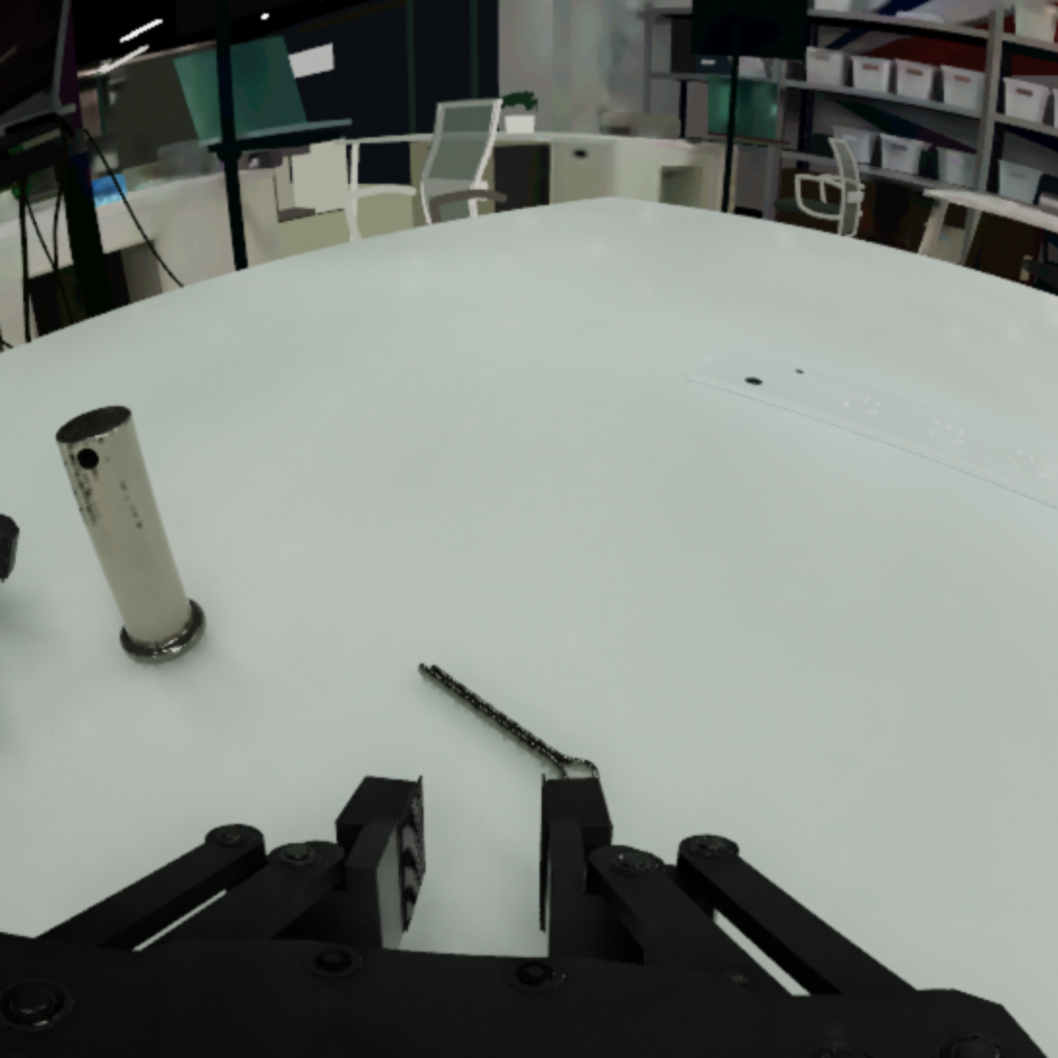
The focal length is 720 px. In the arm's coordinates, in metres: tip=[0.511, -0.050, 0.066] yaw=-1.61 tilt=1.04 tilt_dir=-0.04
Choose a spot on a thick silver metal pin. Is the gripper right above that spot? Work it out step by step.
Thick silver metal pin: at (126, 529)
Where the gripper would land: (491, 892)
Gap right in the image ≈ -0.088 m
Gap up in the image ≈ 0.062 m
Image right, in the arm's axes = (cos(yaw), sin(yaw)) = (cos(-1.61), sin(-1.61)) = (-0.039, -0.999)
Image up, in the arm's axes = (-sin(yaw), cos(yaw)) = (0.999, -0.039)
Move = gap right * image right + gap up * image up = -0.088 * (-0.039, -0.999) + 0.062 * (0.999, -0.039) = (0.065, 0.085) m
Goal = tip + move = (0.511, -0.050) + (0.065, 0.085) = (0.576, 0.035) m
Length of the move = sqrt(0.065^2 + 0.085^2) = 0.107 m
Lined up (within 0.02 m)? 0.107 >= 0.02, so no
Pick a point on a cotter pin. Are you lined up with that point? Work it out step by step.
Cotter pin: at (499, 726)
Where the gripper would land: (491, 892)
Gap right in the image ≈ 0.000 m
Gap up in the image ≈ 0.039 m
Image right, in the arm's axes = (cos(yaw), sin(yaw)) = (cos(-1.61), sin(-1.61)) = (-0.039, -0.999)
Image up, in the arm's axes = (-sin(yaw), cos(yaw)) = (0.999, -0.039)
Move = gap right * image right + gap up * image up = 0.000 * (-0.039, -0.999) + 0.039 * (0.999, -0.039) = (0.039, -0.002) m
Goal = tip + move = (0.511, -0.050) + (0.039, -0.002) = (0.550, -0.052) m
Length of the move = sqrt(0.039^2 + (-0.002)^2) = 0.039 m
Lined up (within 0.02 m)? 0.039 >= 0.02, so no
